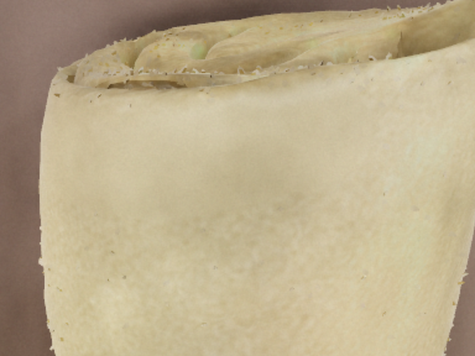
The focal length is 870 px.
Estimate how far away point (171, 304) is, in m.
0.14
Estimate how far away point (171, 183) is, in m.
0.13
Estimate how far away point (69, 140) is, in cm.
13.8
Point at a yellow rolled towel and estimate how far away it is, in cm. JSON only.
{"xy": [308, 195], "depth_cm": 12.5}
